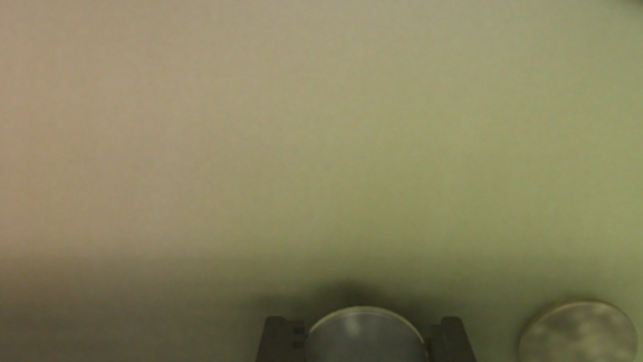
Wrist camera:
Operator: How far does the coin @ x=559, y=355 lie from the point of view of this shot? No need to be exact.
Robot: 15 cm
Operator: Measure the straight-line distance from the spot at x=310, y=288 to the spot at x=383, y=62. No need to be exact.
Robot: 5 cm
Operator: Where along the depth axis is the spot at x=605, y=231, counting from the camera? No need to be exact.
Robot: 14 cm
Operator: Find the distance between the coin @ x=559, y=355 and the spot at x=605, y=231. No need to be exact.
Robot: 3 cm
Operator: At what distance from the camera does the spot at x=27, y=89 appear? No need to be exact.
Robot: 13 cm
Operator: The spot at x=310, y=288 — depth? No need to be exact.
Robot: 14 cm
